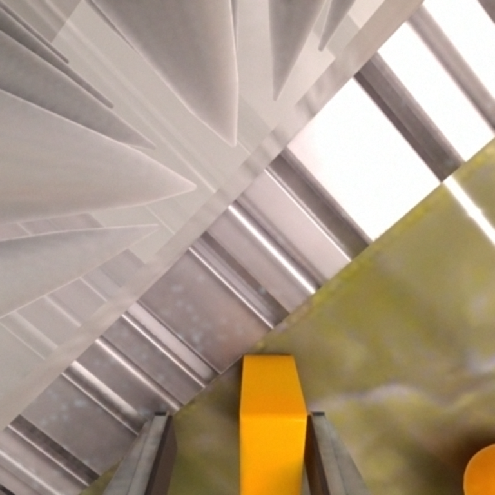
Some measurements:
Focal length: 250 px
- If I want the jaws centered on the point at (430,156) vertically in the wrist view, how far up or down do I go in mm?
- 89 mm up.
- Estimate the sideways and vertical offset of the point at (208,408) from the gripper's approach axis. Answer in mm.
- 14 mm to the left / 12 mm down.
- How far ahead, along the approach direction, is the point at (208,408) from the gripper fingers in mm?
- 12 mm.
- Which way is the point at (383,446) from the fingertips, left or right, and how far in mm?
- 62 mm to the right.
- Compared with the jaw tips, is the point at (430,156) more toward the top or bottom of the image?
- Top.
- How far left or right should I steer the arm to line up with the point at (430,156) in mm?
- 73 mm to the right.
